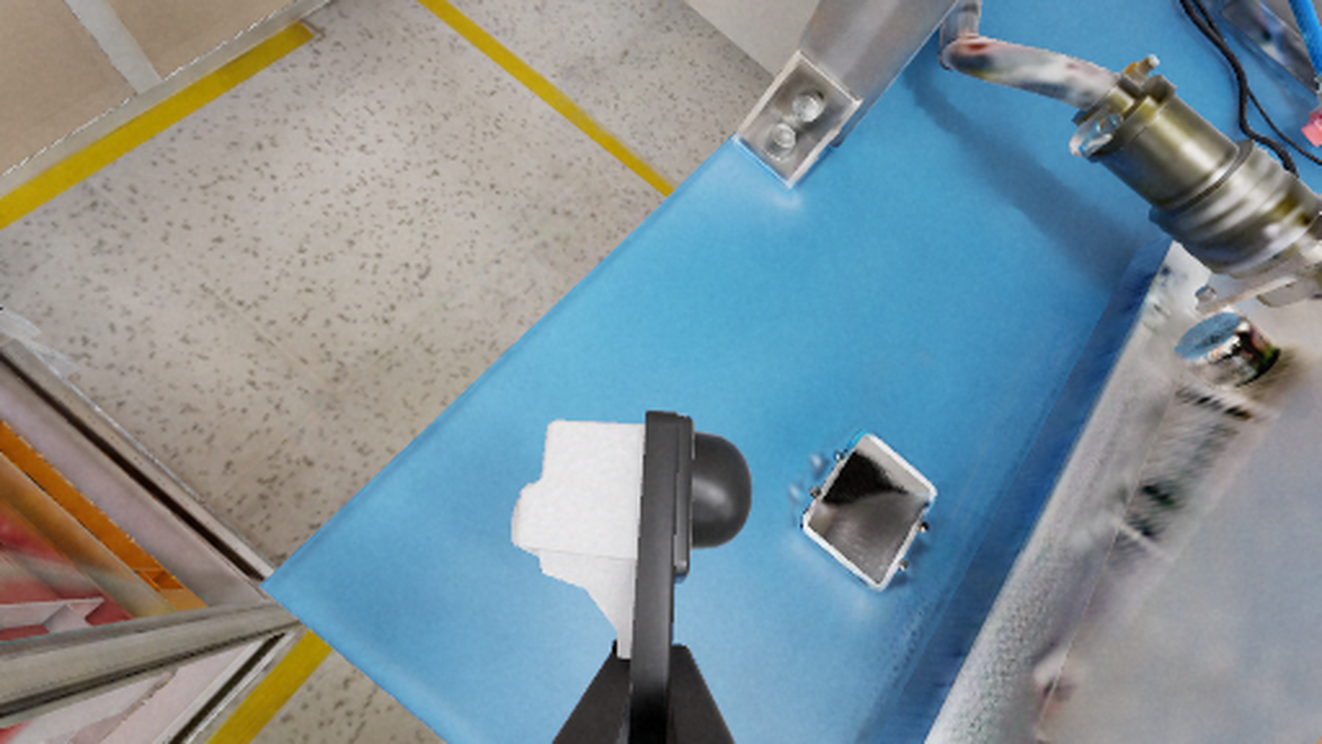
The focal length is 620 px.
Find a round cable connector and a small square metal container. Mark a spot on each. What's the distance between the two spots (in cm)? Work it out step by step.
Round cable connector: pixel (1196, 202), depth ≈ 25.4 cm
Small square metal container: pixel (868, 525), depth ≈ 28.9 cm
Difference in the image plane ≈ 18.6 cm
Depth difference = 28.9 - 25.4 = 3.5 cm
Total distance = √(difference in the image plane² + depth difference²) = √(18.6² + 3.5²) = 18.9 cm
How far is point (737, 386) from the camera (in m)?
0.26
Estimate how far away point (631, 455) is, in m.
0.10
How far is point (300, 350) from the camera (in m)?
1.08
